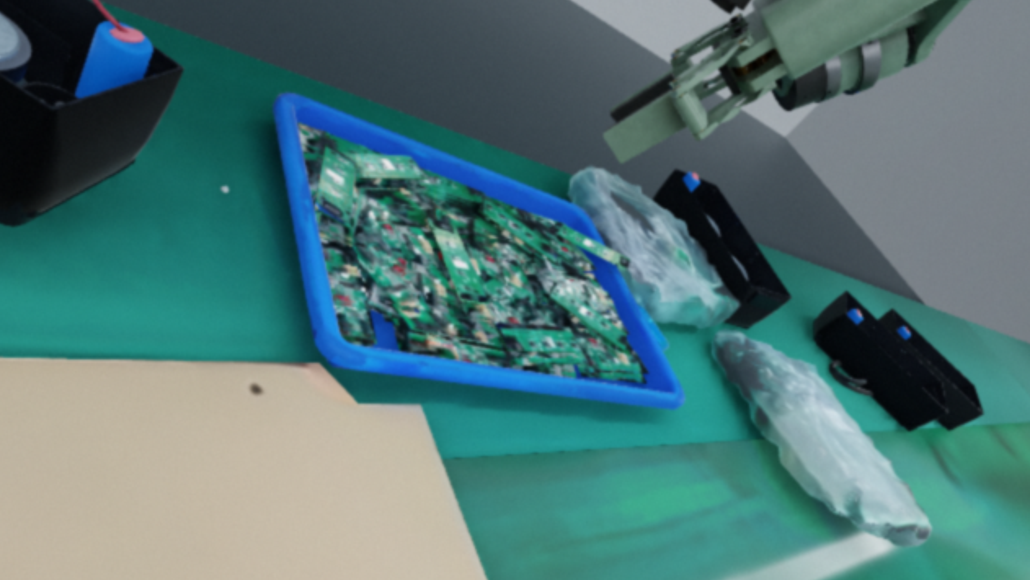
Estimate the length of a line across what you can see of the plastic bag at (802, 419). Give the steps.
Real span ≈ 27.7 cm
Edges: (731, 330), (903, 547)
Span in the image = sqrt((903 - 731)^2 + (547 - 330)^2) = 277 px
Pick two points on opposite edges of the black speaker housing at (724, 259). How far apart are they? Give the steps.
Real span ≈ 23.1 cm
Edges: (668, 176), (764, 318)
Span in the image = sqrt((764 - 668)^2 + (318 - 176)^2) = 171 px
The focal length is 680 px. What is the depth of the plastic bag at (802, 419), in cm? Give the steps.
Depth = focal length * real span / span in the image = 680 * 27.7 / 277 = 68.0 cm
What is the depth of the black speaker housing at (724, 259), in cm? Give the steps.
Depth = focal length * real span / span in the image = 680 * 23.1 / 171 = 91.9 cm
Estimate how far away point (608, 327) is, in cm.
61.1
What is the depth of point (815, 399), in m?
0.759
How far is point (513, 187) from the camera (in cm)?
66.1
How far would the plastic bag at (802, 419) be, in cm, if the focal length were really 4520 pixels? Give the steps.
Depth = focal length * real span / span in the image = 4520 * 27.7 / 277 = 452.0 cm
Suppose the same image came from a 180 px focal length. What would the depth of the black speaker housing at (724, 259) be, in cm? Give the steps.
Depth = focal length * real span / span in the image = 180 * 23.1 / 171 = 24.3 cm
